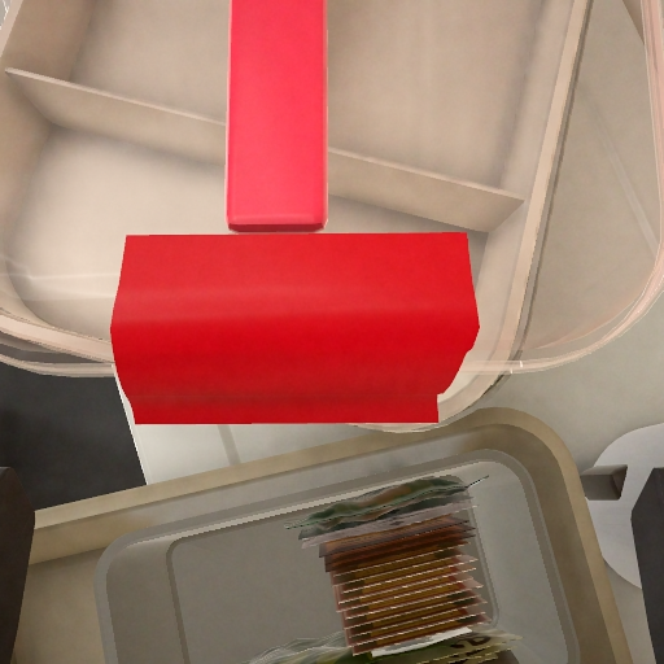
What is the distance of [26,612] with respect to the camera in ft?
1.038

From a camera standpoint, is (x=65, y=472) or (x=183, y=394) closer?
(x=183, y=394)

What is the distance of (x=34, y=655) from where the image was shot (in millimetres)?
313

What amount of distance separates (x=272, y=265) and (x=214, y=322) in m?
0.016

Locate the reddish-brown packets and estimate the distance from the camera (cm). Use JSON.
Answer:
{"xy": [427, 527], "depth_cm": 25.4}

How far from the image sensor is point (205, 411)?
15.9 centimetres

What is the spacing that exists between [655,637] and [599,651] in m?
0.160

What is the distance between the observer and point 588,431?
338 mm

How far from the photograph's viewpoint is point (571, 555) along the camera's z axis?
260mm

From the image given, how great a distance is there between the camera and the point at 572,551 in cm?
25.9

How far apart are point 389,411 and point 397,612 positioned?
0.119m

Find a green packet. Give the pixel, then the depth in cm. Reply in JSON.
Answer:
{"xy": [383, 496], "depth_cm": 25.7}

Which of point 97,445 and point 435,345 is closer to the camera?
point 435,345

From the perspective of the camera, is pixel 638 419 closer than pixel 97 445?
Yes

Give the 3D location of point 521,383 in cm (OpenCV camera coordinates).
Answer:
(8.7, 2.4, 34.2)

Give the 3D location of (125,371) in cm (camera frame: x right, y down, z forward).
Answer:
(-4.1, 0.8, 14.8)

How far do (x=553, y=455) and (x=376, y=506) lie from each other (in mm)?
65

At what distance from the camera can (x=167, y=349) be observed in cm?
14.5

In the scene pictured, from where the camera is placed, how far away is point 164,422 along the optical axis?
0.526 ft
